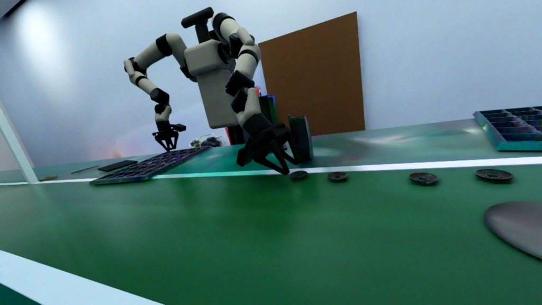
Q1. What's the distance to the dark compartment tray at x=129, y=178 from the camera position?
1: 27.4 inches
2: 15.3 inches
A1. 1

Q2. What's the distance to the point at x=273, y=221 from the camera position?
1: 12.2 inches
2: 8.0 inches
A2. 1

Q3. What's the distance to the point at x=172, y=280 from the camera position?
1: 14.3 inches
2: 34.3 inches
3: 22.1 inches
4: 9.2 inches
A3. 4

Q4. What's the distance to the point at x=298, y=272 from the camera position?
1: 4.2 inches
2: 5.9 inches
3: 3.0 inches
4: 8.3 inches
A4. 4

Q5. What's the distance to the point at x=231, y=134 from the camera position?
1: 91.9 inches
2: 352.2 inches
3: 47.0 inches
4: 179.9 inches
A5. 3

